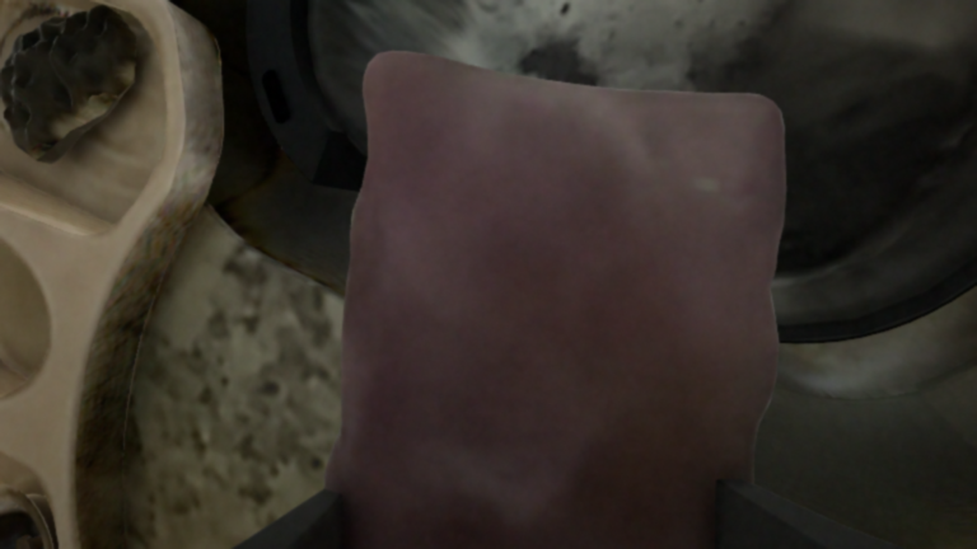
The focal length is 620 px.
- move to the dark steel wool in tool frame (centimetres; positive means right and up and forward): [-15.1, +6.6, +12.5]
